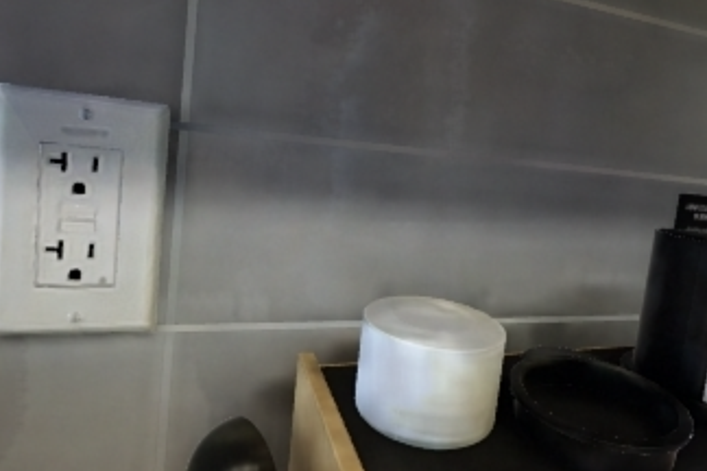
To grasp the white round container at 402,356, what opening width is needed? I need it in inches. roughly 2.3 inches
From the camera, how far is the black utensil? I need it in inches. roughly 7.5 inches
